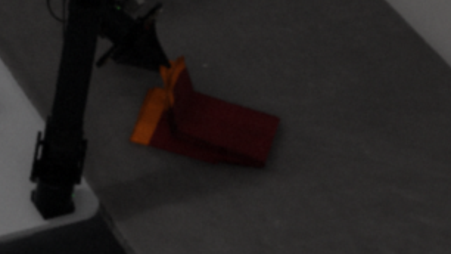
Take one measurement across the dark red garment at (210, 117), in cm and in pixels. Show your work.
Actual size ~ 23.3 cm
Endpoints: (146, 95), (272, 138)
Apparent size = sqrt((272 - 146)**2 + (138 - 95)**2) = 133 px
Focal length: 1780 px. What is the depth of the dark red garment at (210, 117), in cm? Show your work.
Depth = focal length * actual size / apparent size = 1780 * 23.3 / 133 = 311.8 cm
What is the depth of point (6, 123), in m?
3.041
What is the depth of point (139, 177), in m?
2.965
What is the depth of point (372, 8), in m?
3.381
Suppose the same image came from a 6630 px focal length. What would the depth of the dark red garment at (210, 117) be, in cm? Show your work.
Depth = focal length * actual size / apparent size = 6630 * 23.3 / 133 = 1161.5 cm
